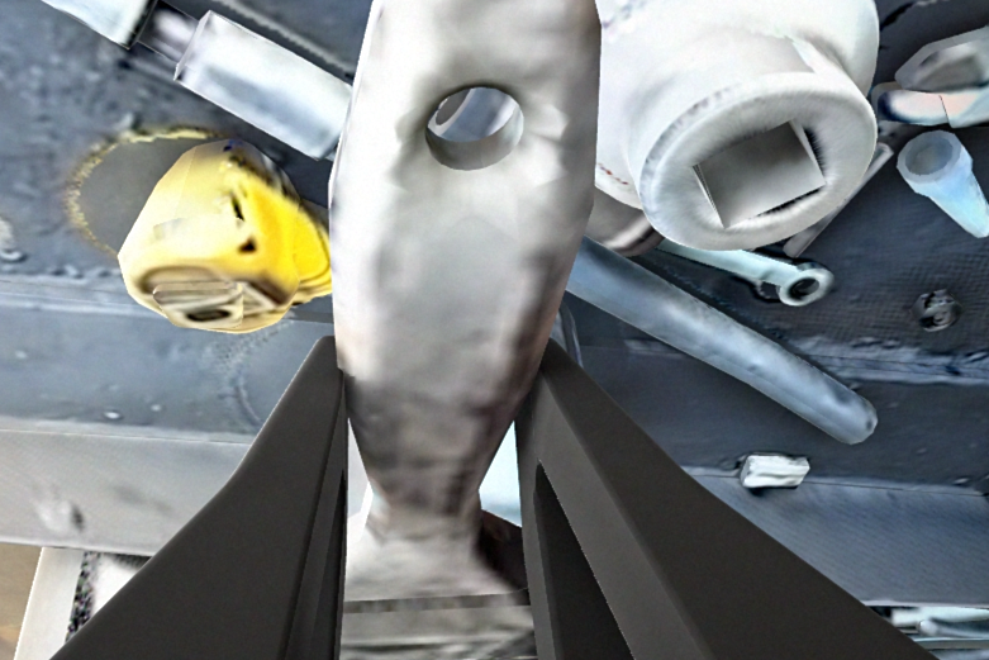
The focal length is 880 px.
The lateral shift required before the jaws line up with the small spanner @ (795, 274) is 127 millimetres to the right.
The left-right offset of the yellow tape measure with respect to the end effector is 45 millimetres to the left.
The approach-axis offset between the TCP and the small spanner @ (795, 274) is 146 millimetres.
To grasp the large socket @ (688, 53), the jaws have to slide right.
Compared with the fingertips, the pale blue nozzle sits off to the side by 147 millimetres to the right.
